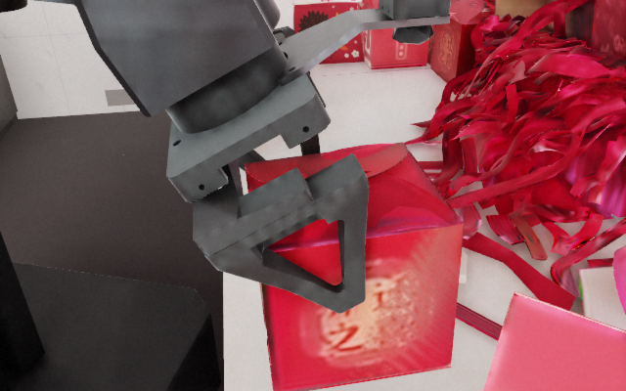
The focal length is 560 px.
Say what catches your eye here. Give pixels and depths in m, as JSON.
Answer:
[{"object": "red ribbon", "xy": [521, 181], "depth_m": 0.493}, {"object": "red strip", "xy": [497, 251], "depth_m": 0.457}]

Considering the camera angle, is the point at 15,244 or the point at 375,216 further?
the point at 15,244

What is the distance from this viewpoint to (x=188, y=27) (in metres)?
0.195

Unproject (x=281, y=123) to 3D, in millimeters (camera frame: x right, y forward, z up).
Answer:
(-12, 204, 26)

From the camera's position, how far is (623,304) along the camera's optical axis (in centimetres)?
17.6

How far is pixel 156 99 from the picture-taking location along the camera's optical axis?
20.5 centimetres

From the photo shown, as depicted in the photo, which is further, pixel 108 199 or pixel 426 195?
pixel 108 199

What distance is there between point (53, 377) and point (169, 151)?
3.049 feet

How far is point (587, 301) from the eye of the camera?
404 mm

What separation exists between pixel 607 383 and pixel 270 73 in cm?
16.9

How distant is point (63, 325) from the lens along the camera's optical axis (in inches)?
43.60

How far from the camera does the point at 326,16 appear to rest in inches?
34.57

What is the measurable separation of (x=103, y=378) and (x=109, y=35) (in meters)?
0.935

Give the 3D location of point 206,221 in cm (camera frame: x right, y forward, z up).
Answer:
(-3.9, 20.6, -1.0)

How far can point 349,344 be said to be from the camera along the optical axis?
0.274 m

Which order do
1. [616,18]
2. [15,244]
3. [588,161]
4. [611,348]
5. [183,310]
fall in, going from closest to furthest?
[611,348], [588,161], [616,18], [183,310], [15,244]

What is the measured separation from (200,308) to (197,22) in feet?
3.314

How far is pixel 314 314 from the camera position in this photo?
260 mm
